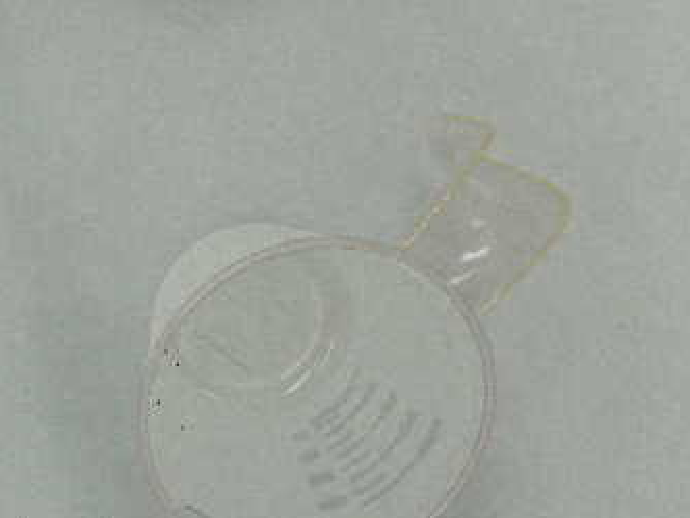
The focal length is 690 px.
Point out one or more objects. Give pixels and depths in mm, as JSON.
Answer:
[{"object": "clear plastic measuring cup", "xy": [366, 429], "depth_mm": 213}]

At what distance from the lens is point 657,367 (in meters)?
0.290

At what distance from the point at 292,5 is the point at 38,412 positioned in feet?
0.513

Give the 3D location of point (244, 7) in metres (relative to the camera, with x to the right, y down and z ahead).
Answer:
(-0.033, -0.076, 0.219)

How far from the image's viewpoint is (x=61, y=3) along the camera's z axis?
20.2 centimetres

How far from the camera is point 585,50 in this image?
0.256 metres

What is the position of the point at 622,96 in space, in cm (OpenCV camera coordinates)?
(8.6, -5.1, 26.4)

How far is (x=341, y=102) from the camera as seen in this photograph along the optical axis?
23.4 cm

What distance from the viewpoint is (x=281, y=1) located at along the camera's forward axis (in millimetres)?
223

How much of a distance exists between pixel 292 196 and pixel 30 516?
0.148 metres

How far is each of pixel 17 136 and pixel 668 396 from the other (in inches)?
10.01

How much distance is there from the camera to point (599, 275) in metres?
0.275

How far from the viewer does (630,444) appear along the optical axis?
0.966 feet

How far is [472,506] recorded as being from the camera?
28.0cm
